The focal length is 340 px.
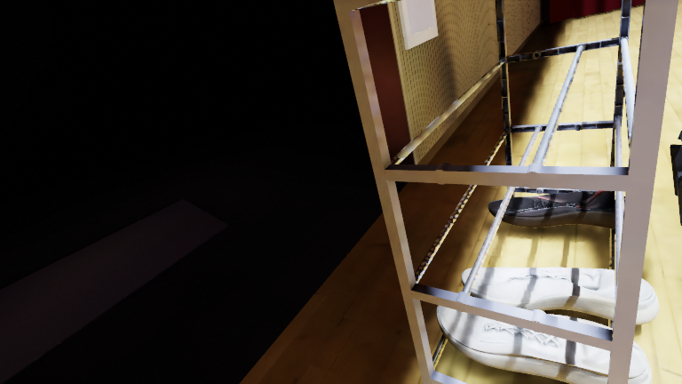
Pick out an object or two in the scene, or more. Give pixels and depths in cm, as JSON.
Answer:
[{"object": "grey metal shoe rack", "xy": [631, 239], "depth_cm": 25.0}]

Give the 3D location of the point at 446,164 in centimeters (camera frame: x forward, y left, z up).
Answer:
(32.1, -9.9, 2.6)

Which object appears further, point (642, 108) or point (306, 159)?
point (306, 159)

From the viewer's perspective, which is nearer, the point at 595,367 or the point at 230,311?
the point at 595,367

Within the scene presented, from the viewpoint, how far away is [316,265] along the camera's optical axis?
85.6 cm

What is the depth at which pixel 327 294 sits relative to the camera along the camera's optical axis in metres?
0.75

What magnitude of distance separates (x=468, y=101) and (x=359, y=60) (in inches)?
59.20

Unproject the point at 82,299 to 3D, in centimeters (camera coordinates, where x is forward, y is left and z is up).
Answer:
(98.8, 74.8, -30.9)

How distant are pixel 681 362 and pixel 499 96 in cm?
157.9

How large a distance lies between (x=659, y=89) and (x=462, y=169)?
13.6 centimetres

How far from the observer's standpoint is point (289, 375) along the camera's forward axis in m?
0.59

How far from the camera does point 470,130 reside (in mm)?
1454

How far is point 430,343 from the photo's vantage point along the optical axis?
1.888ft

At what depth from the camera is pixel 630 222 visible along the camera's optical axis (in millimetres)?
245

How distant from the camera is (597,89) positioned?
151.7cm

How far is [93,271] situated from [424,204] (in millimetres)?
1091

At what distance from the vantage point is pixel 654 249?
0.64 m

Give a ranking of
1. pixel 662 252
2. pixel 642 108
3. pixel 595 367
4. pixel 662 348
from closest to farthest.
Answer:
1. pixel 642 108
2. pixel 595 367
3. pixel 662 348
4. pixel 662 252
